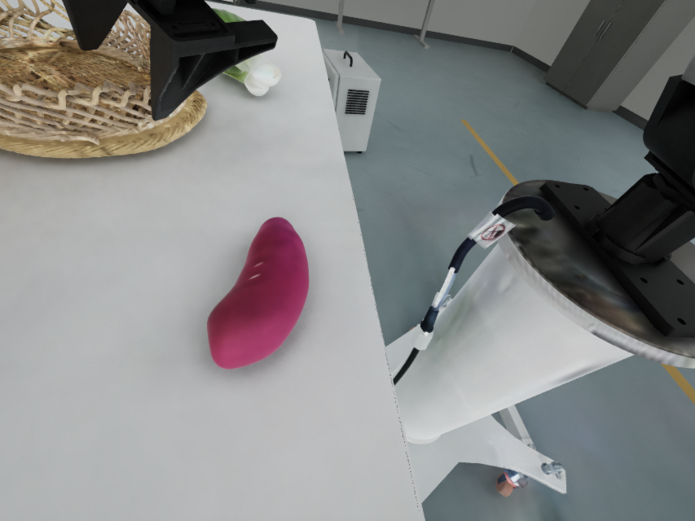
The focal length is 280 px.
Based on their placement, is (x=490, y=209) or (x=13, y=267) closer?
(x=13, y=267)

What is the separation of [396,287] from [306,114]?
0.88m

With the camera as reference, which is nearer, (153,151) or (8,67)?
(153,151)

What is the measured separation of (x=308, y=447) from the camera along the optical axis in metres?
0.14

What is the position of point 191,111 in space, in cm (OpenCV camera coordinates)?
(-17.2, -16.5, 30.9)

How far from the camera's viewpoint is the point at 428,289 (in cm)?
117.8

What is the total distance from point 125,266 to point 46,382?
7.4 cm

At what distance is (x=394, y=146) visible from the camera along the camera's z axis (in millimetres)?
1971

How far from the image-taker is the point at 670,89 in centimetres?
20.7

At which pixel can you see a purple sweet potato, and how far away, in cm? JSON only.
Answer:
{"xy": [263, 291], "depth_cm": 14.4}

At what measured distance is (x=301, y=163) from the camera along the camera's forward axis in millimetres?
298

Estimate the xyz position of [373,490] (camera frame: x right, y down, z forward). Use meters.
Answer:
(0.012, 0.107, 0.129)

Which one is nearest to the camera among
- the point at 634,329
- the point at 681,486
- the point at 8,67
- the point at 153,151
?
the point at 634,329

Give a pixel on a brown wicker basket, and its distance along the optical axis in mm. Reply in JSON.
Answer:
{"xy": [89, 97], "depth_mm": 220}

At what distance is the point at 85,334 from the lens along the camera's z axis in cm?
15.5

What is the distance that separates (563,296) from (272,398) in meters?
0.24

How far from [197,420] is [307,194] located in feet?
0.64

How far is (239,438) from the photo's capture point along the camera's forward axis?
0.443ft

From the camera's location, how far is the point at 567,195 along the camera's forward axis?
0.32 meters
